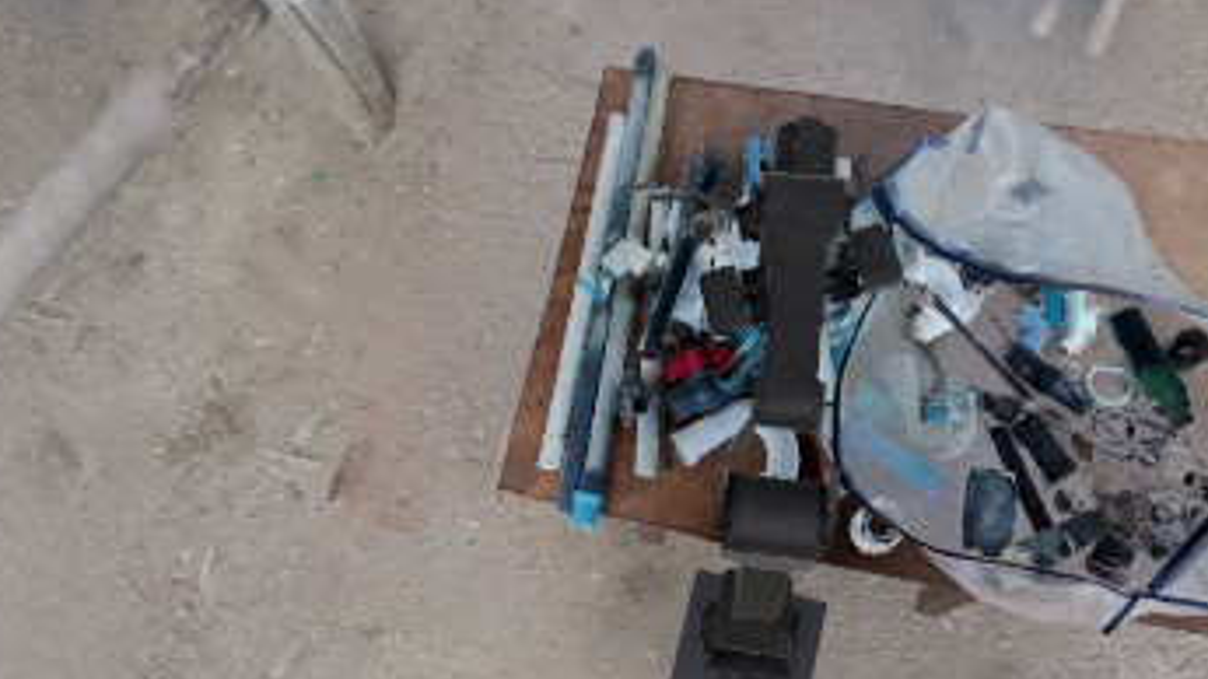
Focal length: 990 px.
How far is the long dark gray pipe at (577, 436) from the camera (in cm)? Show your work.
Physical size ≈ 25.4 cm
Edges: (564, 514), (602, 301)
Apparent size = √((602 − 564)² + (514 − 301)²) = 216 px
Distance = focal length × physical size / apparent size = 990 × 25.4 / 216 = 116.4 cm
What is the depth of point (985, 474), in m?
1.021
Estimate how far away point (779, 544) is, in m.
0.681
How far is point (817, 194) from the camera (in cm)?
76.4
